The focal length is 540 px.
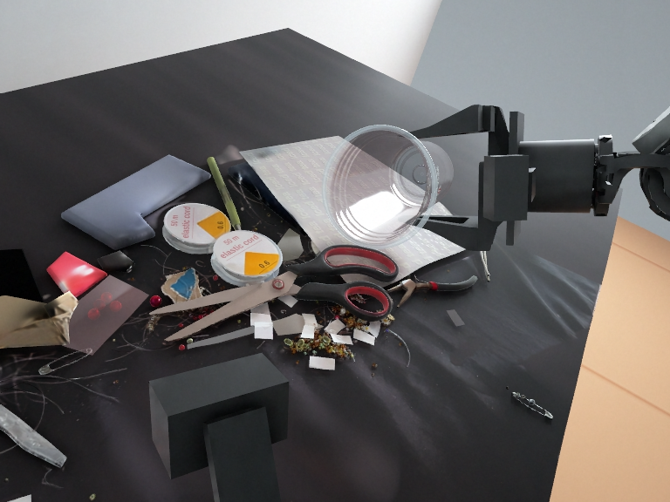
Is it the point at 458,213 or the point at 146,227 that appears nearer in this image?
the point at 146,227

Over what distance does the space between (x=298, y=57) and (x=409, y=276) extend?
1.877 feet

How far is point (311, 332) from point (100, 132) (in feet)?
1.170

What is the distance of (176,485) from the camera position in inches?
13.20

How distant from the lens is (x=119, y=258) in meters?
0.461

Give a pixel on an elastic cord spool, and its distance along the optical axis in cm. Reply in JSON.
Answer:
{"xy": [242, 247], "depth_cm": 50.0}

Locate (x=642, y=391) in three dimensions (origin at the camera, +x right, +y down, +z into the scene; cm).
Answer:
(94.8, 43.4, 165.1)

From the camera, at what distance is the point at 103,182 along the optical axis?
54.3 cm

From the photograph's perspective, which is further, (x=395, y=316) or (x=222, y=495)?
(x=395, y=316)

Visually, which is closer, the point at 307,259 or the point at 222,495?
the point at 222,495

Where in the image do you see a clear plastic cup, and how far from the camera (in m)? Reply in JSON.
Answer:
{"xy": [358, 199], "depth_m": 0.447}

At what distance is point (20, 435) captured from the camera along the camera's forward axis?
1.075ft

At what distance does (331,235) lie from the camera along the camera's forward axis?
55.6 centimetres

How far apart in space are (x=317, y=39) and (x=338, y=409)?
1440mm

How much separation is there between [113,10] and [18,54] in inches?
7.46

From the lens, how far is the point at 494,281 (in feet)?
1.951

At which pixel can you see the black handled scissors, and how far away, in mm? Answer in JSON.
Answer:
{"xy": [255, 296], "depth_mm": 463}

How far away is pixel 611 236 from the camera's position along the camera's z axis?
0.752 m

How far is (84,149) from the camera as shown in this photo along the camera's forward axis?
1.894ft

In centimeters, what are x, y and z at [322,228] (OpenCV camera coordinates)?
(-1.3, -2.3, 55.5)
